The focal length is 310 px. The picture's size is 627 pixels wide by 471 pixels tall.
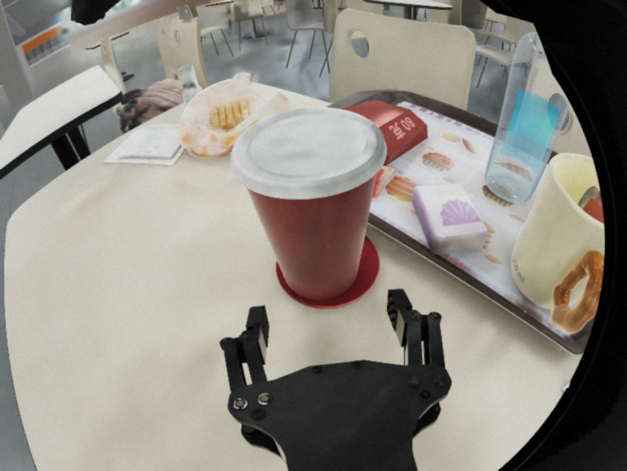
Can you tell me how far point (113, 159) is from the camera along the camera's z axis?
442mm

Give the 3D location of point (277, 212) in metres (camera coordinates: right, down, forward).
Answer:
(-0.019, -0.012, 0.162)

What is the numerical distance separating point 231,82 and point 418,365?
456 mm

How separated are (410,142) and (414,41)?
0.377 metres

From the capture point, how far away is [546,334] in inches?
7.04

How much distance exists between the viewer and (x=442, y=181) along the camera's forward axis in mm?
322

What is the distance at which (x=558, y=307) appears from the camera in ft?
0.532

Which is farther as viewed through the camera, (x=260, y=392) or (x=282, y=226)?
(x=282, y=226)

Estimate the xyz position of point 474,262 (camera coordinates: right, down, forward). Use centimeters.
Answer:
(14.3, 2.4, 24.8)

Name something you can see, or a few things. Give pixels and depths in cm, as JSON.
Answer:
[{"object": "white paper", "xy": [162, 142], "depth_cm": 45.3}, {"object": "tray", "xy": [540, 329], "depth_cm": 18.2}, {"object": "clear water bottle", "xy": [528, 132], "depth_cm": 22.7}]

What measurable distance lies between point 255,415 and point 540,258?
0.212 m

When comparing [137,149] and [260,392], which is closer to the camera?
[260,392]

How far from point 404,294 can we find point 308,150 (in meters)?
0.095

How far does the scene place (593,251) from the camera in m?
0.137

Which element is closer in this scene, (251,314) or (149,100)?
(251,314)

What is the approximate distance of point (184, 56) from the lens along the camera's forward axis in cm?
114.9

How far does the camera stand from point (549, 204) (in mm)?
167
